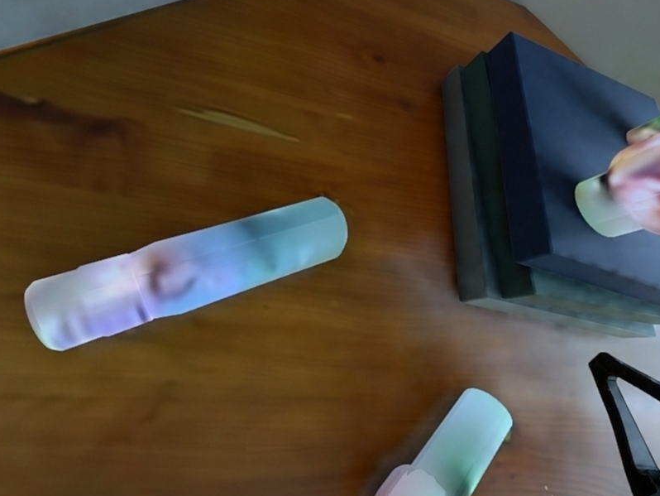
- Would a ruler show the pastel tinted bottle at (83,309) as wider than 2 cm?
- Yes
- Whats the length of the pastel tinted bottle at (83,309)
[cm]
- About 15.8 cm
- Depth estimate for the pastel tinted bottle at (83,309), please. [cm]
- About 14.4 cm
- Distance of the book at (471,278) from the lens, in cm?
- About 24.8 cm
